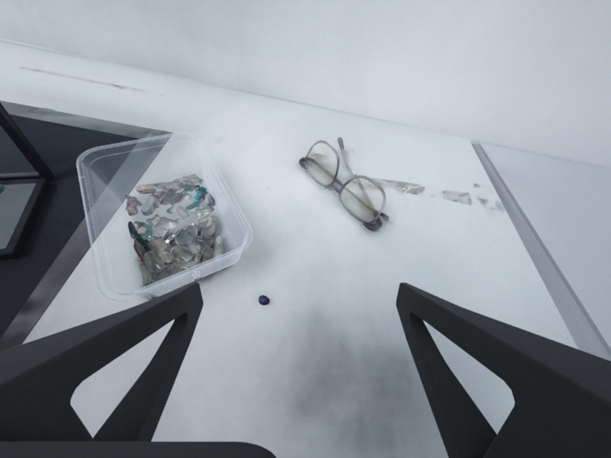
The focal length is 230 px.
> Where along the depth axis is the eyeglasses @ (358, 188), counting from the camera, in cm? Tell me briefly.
The distance between the lens and the eyeglasses @ (358, 188) is 27.3 cm.
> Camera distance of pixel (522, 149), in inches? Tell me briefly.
From where the picture was taken, pixel (522, 149) is about 18.4 in away.
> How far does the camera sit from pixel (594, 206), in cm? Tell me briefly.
In camera coordinates, pixel (594, 206) has a depth of 39.6 cm.
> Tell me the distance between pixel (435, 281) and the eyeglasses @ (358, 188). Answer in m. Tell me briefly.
The actual distance between pixel (435, 281) and the eyeglasses @ (358, 188) is close to 0.140 m.
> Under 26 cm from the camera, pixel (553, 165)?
No
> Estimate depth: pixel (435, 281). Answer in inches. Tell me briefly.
The range from the camera to pixel (435, 281) is 10.2 in.
